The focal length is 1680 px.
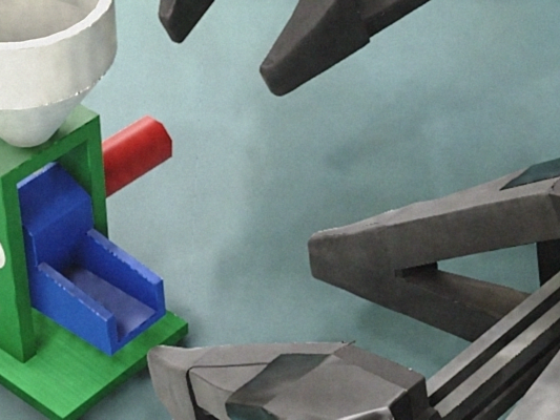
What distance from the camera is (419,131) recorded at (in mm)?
518

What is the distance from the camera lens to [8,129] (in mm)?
390

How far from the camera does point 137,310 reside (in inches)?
16.68

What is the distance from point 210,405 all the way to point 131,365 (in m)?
0.098

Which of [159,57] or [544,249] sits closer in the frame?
[544,249]

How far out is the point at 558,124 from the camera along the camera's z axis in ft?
1.713

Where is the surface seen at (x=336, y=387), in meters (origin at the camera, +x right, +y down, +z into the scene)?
(0.010, 0.032, 0.302)

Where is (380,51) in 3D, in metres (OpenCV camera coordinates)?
(0.033, -0.052, 0.551)

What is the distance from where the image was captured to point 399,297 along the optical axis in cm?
39.5

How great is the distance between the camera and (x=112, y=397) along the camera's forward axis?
17.02 inches

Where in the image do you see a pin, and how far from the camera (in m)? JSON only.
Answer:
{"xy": [123, 168], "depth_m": 0.435}

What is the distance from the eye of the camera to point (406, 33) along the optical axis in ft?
1.835

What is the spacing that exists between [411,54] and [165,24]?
0.117m

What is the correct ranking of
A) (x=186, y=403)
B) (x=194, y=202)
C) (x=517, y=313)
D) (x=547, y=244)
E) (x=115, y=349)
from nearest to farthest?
(x=517, y=313) → (x=186, y=403) → (x=547, y=244) → (x=115, y=349) → (x=194, y=202)

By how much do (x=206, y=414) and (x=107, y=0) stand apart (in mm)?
97

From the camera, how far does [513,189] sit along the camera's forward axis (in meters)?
0.364

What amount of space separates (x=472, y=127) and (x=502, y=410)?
212mm

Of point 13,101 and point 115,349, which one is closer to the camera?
point 13,101
